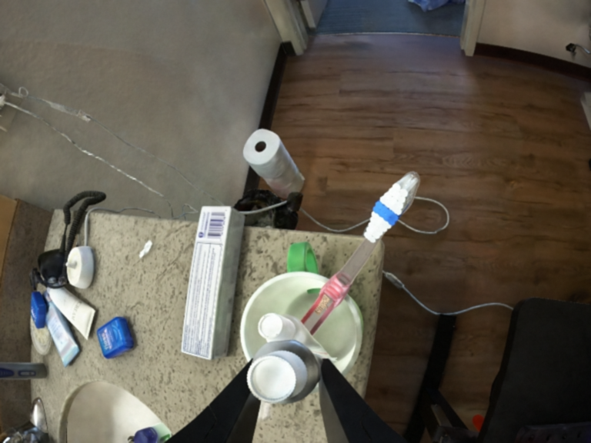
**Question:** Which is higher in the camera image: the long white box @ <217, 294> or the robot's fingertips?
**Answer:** In the camera image, the long white box @ <217, 294> appears higher than the robot's fingertips.

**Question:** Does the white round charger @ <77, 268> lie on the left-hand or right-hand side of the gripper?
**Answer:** Left, I think.

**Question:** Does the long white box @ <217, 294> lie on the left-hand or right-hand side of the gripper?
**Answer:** Left, I think.

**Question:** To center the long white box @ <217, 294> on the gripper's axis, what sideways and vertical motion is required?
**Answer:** Go 6.8cm left and 5.7cm down.

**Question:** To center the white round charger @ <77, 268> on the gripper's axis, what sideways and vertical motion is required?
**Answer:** The gripper should go 29.8cm left and 8.5cm down.

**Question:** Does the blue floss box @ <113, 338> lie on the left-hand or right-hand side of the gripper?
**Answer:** Left, I think.

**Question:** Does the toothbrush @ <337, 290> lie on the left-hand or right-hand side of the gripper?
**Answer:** Right, I think.

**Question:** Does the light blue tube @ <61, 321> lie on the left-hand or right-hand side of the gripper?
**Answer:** Left, I think.

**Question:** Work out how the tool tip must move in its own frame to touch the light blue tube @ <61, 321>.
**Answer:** Shift 34.5cm left, 16.2cm down and 15.7cm forward.

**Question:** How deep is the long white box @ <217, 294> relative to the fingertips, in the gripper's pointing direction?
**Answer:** I'd say 12.4cm.

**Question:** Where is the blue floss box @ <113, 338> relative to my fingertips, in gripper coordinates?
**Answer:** You'd move 21.4cm left, 13.8cm down and 12.6cm forward.

